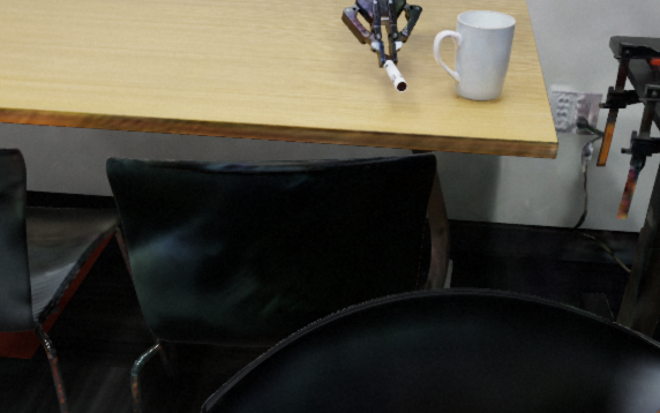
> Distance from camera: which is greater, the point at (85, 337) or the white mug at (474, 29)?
Checking the point at (85, 337) against the white mug at (474, 29), the farther from the camera turns out to be the point at (85, 337).
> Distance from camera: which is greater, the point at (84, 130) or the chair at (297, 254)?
Checking the point at (84, 130) against the chair at (297, 254), the farther from the camera turns out to be the point at (84, 130).
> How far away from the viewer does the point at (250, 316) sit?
In camera coordinates, the point at (250, 316) has a depth of 117.7cm.
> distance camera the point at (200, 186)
From the lens, the point at (200, 186) is about 105.5cm away.
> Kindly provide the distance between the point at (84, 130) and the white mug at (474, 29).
As the crow flies, the point at (84, 130) to the white mug at (474, 29) is 142.4cm.
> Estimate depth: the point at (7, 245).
From the lens, the point at (7, 245) is about 118.5cm away.
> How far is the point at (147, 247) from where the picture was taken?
The point at (147, 247) has a depth from the camera of 114.5cm.
